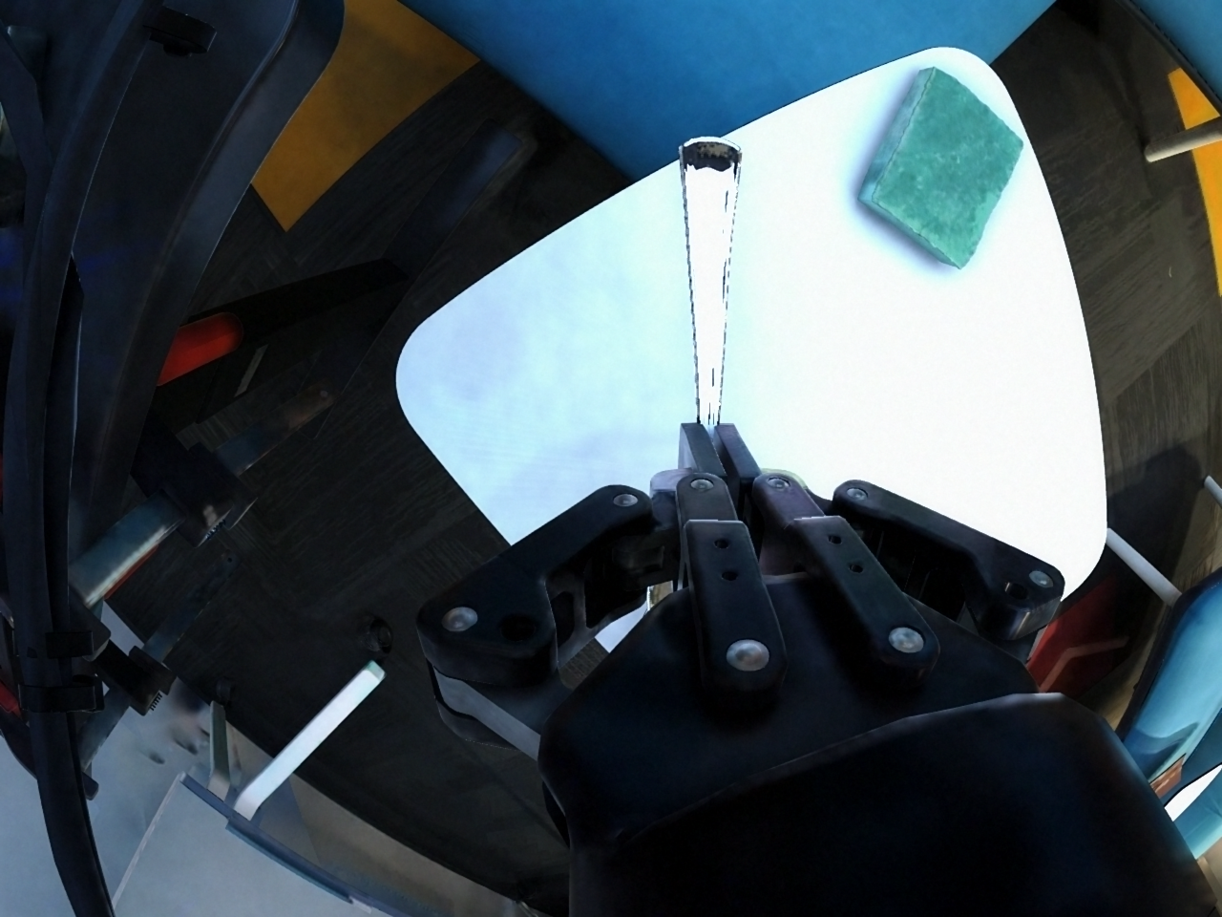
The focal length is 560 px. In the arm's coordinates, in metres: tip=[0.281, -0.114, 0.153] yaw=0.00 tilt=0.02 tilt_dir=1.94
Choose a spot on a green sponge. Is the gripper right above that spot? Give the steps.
Green sponge: at (942, 173)
Spot straight below the gripper: (669, 370)
Offset right in the image ≈ 0.122 m
Offset up in the image ≈ 0.105 m
Image right, in the arm's axes = (cos(yaw), sin(yaw)) = (cos(0.00), sin(0.00)) = (1.000, 0.000)
Image up, in the arm's axes = (-sin(yaw), cos(yaw)) = (0.000, 1.000)
Move = offset right × image right + offset up × image up = 0.122 × (1.000, 0.000) + 0.105 × (0.000, 1.000) = (0.122, 0.105) m
Goal = tip + move = (0.281, -0.114) + (0.122, 0.105) = (0.403, -0.009) m
Length of the move = √(0.122² + 0.105²) = 0.161 m
Lined up (within 0.02 m)? 0.161 ≥ 0.02, so no
